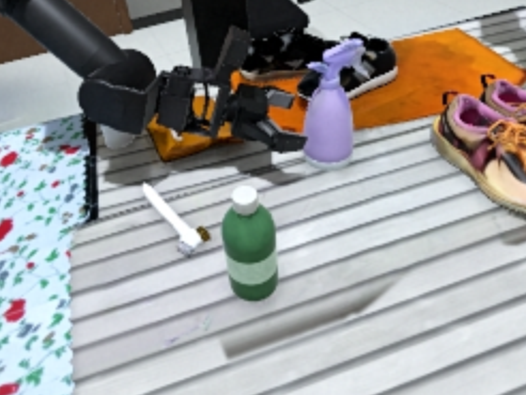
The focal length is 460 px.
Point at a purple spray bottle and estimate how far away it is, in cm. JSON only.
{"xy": [336, 141], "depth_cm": 71.9}
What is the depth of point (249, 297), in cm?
57.1
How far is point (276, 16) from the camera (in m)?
2.06
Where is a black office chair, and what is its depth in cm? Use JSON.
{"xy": [274, 7], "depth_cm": 213.3}
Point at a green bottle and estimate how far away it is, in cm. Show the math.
Location: (246, 270)
Endpoints: (222, 245), (275, 241)
Size in pixels = √((275 - 222)² + (245 - 241)²) = 53 px
Actual size ≈ 6.0 cm
Depth = focal length × actual size / size in pixels = 460 × 6.0 / 53 = 52.1 cm
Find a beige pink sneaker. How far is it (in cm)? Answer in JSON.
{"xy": [507, 154], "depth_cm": 65.0}
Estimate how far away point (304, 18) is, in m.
2.02
